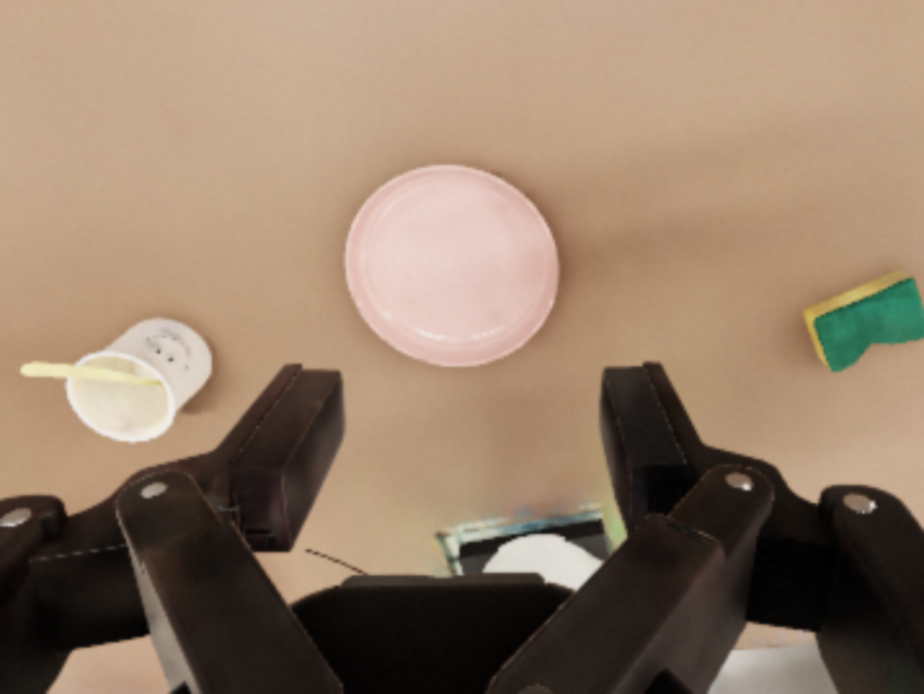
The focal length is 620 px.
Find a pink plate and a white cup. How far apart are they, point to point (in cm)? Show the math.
Pink plate: at (421, 233), depth ≈ 59.0 cm
White cup: at (99, 408), depth ≈ 58.5 cm
Gap across the image ≈ 34.5 cm
Depth gap = 59.0 − 58.5 = 0.5 cm
Total distance = √(gap across the image² + depth gap²) = √(34.5² + 0.5²) = 34.5 cm
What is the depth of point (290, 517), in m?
0.123
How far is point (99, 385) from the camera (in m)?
0.593
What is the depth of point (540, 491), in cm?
71.7
